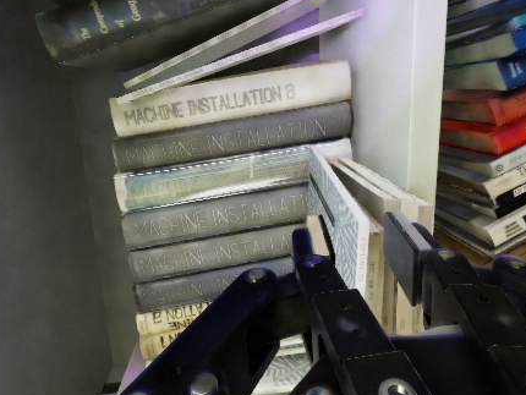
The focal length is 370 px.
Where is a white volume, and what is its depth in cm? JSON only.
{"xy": [324, 81], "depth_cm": 39.0}
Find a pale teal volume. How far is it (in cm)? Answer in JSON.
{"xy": [263, 165], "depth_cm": 39.6}
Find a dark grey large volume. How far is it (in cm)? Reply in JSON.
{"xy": [166, 7], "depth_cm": 30.0}
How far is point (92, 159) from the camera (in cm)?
54.8
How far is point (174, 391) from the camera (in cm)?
7.3
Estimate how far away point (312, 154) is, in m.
0.353
